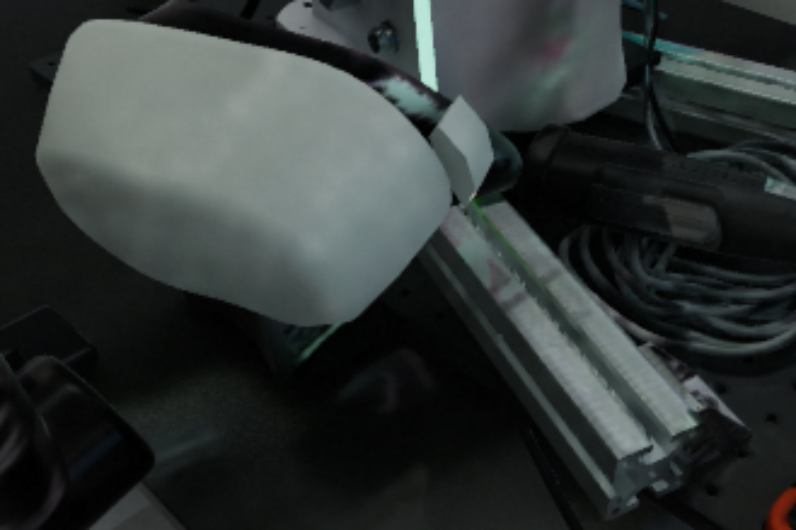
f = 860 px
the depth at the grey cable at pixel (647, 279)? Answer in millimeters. 407 millimetres
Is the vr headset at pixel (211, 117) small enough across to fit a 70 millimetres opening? nope
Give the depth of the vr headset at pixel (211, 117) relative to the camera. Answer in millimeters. 287 millimetres
